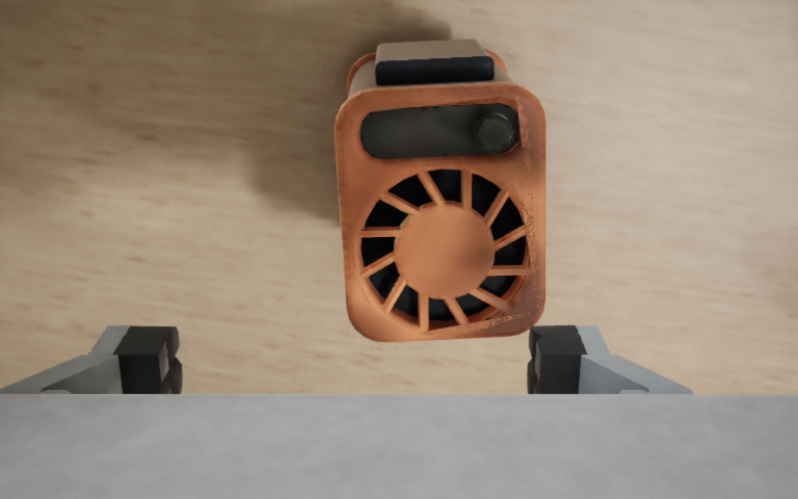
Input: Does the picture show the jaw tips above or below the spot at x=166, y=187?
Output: below
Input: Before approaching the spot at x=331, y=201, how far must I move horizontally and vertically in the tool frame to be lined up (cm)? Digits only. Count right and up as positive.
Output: [-1.5, -1.1]
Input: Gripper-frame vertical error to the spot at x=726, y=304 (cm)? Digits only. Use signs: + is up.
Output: -5.4
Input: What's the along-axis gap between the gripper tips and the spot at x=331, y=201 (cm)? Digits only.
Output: 15.0
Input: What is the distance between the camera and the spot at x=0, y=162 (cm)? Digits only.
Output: 35.0
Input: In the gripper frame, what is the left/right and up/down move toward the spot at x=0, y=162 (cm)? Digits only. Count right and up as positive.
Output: [-13.9, 0.4]
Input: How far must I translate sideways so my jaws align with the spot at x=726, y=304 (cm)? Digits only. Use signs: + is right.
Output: 14.0
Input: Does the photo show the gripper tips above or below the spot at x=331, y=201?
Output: below
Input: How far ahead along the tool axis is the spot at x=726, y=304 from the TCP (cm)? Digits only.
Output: 15.1
